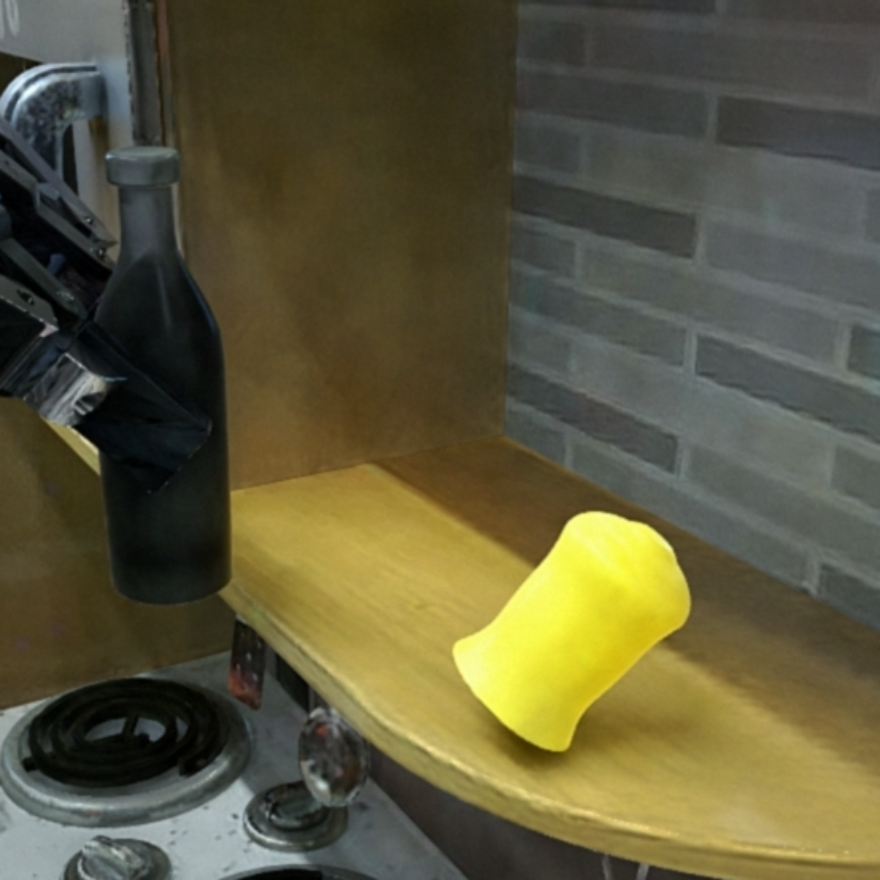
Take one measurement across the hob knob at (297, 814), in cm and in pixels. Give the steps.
Actual span ≈ 2.8 cm
Opposite edges: (272, 789), (311, 828)
Span in pixels = sqrt((311 - 272)^2 + (828 - 789)^2) = 55 px
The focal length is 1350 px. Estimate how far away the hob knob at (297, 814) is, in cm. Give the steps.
Depth = focal length * actual span / span in pixels = 1350 * 2.8 / 55 = 68.7 cm
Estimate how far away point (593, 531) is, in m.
0.283
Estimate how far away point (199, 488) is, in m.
0.327
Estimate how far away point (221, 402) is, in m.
0.327
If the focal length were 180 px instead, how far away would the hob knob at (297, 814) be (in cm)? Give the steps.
Depth = focal length * actual span / span in pixels = 180 * 2.8 / 55 = 9.2 cm
